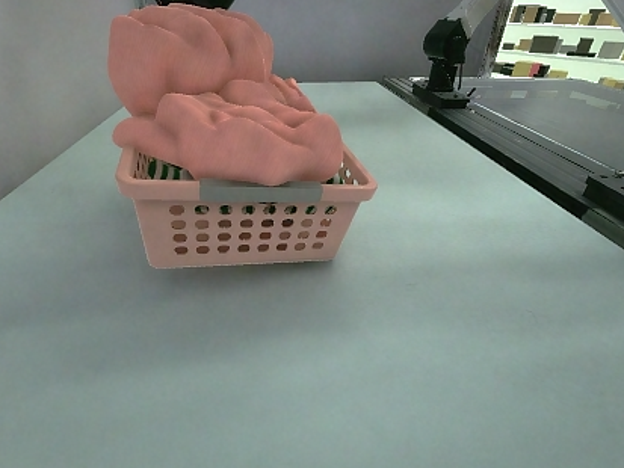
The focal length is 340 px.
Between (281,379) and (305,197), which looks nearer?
(281,379)

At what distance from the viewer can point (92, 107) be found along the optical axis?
665 millimetres

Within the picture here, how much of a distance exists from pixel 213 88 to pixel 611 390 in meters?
0.36

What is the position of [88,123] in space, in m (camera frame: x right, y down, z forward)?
(-0.442, -0.219, 0.646)

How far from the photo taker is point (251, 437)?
7.79 inches

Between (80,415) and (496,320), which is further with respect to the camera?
(496,320)

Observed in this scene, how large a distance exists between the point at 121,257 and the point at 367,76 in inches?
40.68

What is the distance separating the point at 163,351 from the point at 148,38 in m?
0.23

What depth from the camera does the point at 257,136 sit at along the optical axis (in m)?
0.23

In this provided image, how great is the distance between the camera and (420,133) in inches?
26.22

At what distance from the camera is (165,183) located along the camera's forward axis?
0.723ft

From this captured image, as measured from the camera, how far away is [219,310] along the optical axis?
0.28m

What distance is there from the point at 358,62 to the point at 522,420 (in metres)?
1.11

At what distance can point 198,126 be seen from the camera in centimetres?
23.1

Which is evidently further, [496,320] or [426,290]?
[426,290]

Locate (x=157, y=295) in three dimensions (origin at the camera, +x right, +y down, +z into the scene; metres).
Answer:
(-0.134, 0.053, 0.288)

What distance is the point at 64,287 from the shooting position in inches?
11.48
